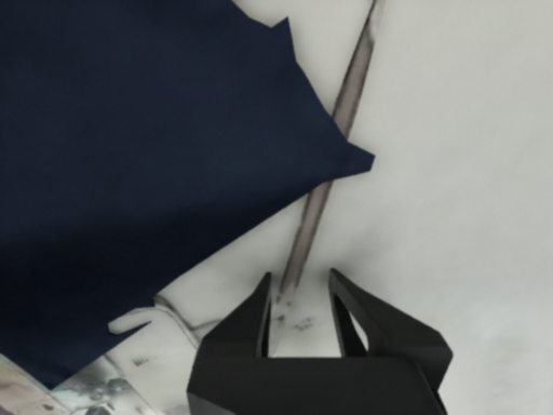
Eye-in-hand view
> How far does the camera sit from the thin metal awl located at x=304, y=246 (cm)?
14.8 cm
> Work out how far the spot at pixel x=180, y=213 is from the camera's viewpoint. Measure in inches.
5.0 in
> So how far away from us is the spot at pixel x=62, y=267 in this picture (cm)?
13.7 cm
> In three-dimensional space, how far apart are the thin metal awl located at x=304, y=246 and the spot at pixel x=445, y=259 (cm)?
8.8 cm
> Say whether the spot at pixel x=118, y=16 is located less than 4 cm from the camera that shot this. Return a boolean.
false
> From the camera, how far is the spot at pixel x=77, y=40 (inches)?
3.8 in
